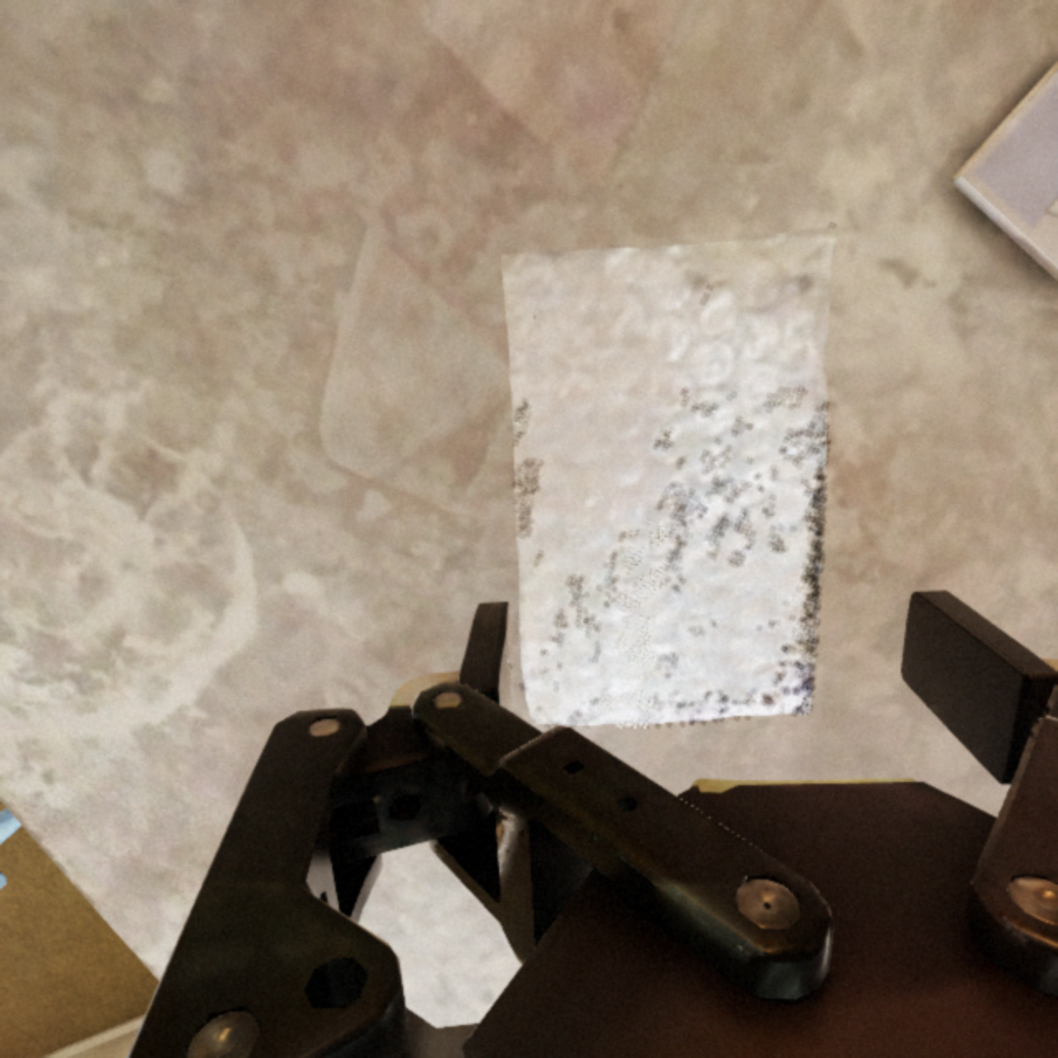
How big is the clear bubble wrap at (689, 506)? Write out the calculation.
Real span ≈ 12.6 cm
Edge pixels: (679, 236), (698, 723)
Span in the image = sqrt((698 - 679)^2 + (723 - 236)^2) = 487 px
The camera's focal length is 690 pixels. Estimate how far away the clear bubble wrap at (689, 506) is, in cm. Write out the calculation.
Depth = focal length * real span / span in the image = 690 * 12.6 / 487 = 17.9 cm
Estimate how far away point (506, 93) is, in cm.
16.1
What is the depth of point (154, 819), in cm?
22.4
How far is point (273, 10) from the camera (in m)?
0.158
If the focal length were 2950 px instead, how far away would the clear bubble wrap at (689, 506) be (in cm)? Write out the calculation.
Depth = focal length * real span / span in the image = 2950 * 12.6 / 487 = 76.3 cm
